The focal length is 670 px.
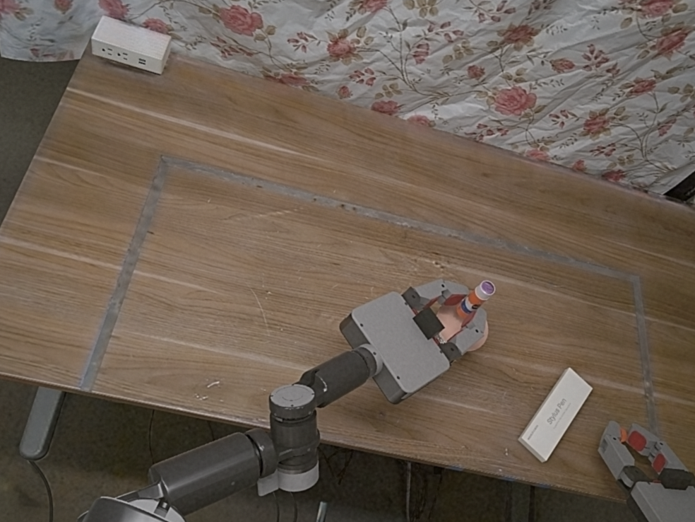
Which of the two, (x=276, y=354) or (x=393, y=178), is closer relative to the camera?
(x=276, y=354)

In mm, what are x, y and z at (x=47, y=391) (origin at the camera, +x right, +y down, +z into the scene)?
(-812, 353, 1835)

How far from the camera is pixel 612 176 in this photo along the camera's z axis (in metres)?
1.62

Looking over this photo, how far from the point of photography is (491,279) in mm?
1376

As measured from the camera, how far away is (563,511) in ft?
6.38

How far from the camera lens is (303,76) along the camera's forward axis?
4.630 feet

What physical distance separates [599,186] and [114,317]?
44.18 inches

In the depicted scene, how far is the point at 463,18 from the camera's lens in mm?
1237

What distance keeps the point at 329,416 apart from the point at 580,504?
1071mm

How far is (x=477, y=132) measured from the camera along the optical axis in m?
1.52

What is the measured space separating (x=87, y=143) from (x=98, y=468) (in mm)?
969

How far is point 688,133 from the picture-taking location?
4.821ft

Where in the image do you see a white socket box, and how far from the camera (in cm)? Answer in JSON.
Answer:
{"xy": [119, 47], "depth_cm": 132.4}

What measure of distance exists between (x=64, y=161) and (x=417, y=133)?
0.73 m

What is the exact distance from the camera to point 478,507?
2.05 m

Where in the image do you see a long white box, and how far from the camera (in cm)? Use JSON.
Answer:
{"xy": [547, 424], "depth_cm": 124.0}

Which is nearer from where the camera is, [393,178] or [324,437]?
[324,437]

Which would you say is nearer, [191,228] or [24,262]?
[24,262]

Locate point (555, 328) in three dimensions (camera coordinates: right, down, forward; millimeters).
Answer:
(423, 137, 1364)
